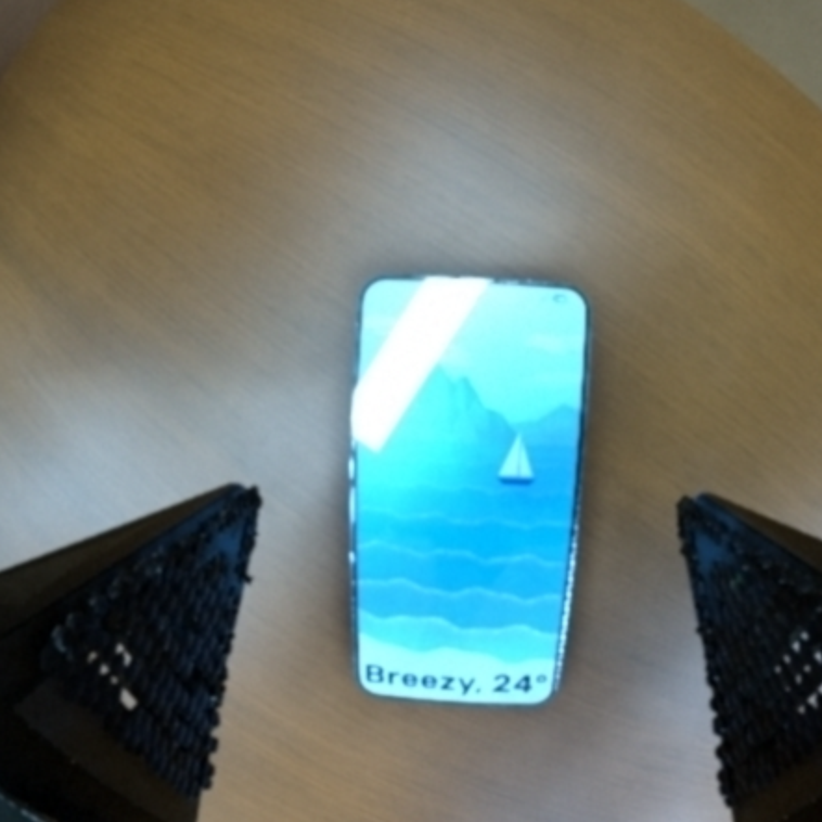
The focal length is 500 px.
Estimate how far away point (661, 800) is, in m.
0.16
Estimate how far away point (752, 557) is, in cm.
7.0
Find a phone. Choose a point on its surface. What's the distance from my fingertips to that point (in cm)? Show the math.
Where the fingertips would meet: pixel (470, 507), depth ≈ 10.0 cm
Phone: pixel (509, 366), depth ≈ 14.8 cm
Forward = object depth − fingertip depth = 14.8 − 10.0 = 4.8 cm
Right of the fingertips ≈ 1.1 cm
Down from the fingertips ≈ -2.9 cm
Distance = √(forward² + right² + down²) = √(4.8² + 1.1² + (-2.9)²) = 5.7 cm
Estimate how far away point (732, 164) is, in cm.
16.0
